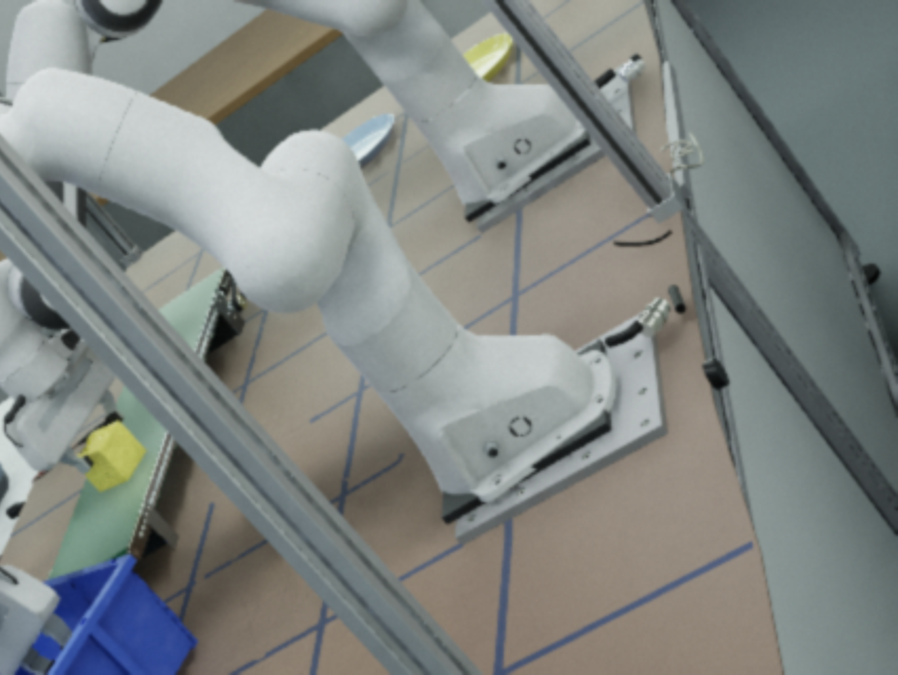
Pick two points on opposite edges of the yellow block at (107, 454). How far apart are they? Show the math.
Real size ≈ 8.3 cm
Edges: (89, 436), (130, 477)
Apparent size = sqrt((130 - 89)^2 + (477 - 436)^2) = 58 px
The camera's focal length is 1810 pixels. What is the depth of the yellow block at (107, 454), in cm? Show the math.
Depth = focal length * real size / apparent size = 1810 * 8.3 / 58 = 259.0 cm
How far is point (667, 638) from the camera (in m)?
1.50
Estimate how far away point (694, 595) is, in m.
1.52
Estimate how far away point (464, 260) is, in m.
2.45
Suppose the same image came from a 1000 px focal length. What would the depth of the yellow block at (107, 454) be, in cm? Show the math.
Depth = focal length * real size / apparent size = 1000 * 8.3 / 58 = 143.1 cm
